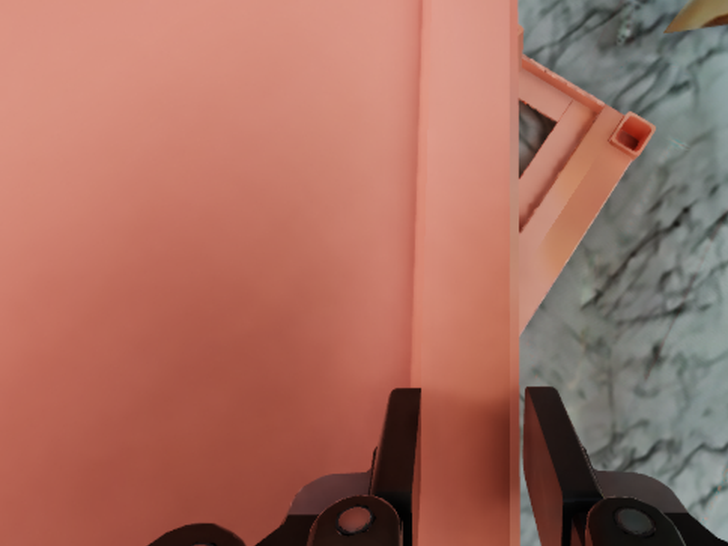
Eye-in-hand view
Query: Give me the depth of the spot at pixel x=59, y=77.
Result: Approx. 5.5 inches
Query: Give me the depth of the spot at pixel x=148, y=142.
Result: Approx. 5.2 inches
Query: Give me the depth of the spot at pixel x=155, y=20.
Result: Approx. 5.4 inches
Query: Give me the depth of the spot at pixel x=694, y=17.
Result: Approx. 10.6 inches
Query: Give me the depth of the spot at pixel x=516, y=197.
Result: Approx. 4.2 inches
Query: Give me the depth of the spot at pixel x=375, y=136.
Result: Approx. 4.7 inches
